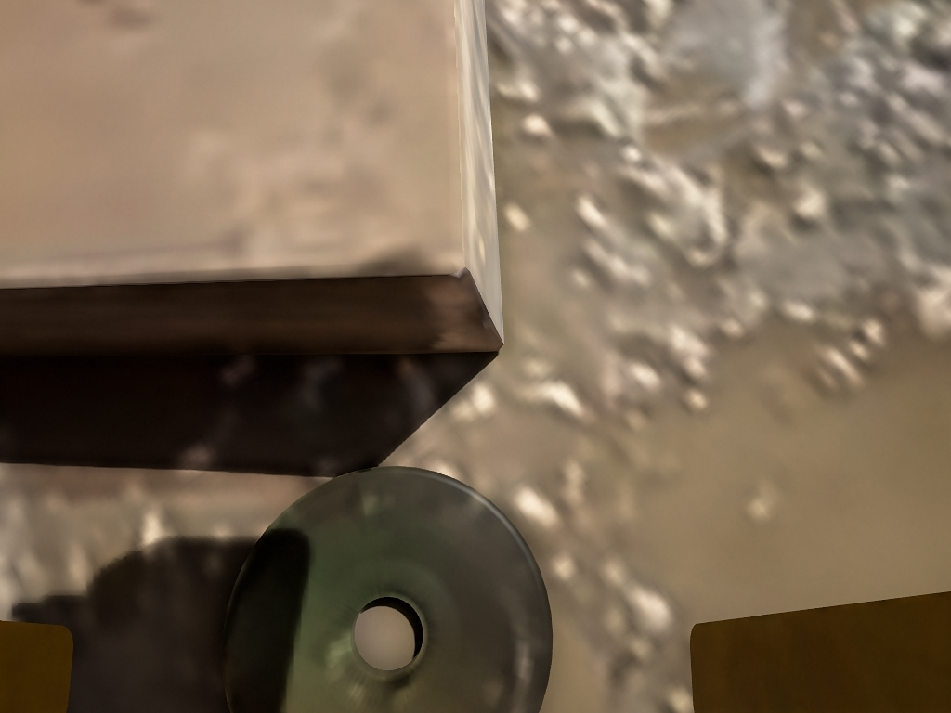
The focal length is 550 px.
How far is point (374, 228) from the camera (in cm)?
9.2
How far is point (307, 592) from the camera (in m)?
0.12
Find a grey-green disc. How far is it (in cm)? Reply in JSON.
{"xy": [309, 650], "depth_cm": 12.1}
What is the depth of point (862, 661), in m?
0.05
